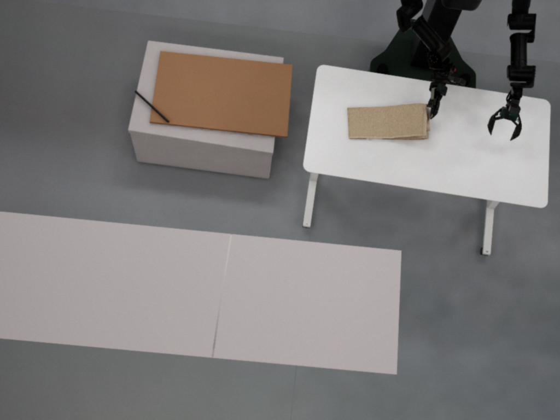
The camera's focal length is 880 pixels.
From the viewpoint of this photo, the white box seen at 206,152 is 4.81 metres away.
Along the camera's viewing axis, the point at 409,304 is 4.84 metres out.
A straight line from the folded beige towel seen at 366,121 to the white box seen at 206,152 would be 0.97 metres long.
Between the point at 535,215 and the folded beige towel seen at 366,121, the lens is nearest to the folded beige towel seen at 366,121.
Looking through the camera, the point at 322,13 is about 5.47 metres away.
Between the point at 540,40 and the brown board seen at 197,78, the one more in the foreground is the brown board seen at 197,78.
